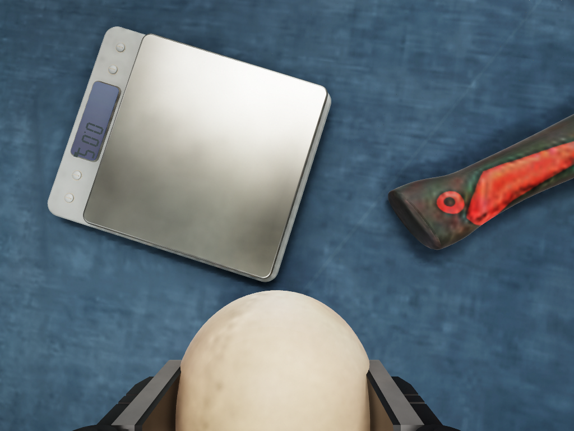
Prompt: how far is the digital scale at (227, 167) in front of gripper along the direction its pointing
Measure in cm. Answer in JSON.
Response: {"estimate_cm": 5.6}

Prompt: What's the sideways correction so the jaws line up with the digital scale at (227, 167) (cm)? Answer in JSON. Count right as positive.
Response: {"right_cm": -2.5}

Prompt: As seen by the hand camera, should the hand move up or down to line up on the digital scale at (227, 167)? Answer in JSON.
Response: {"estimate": "up"}

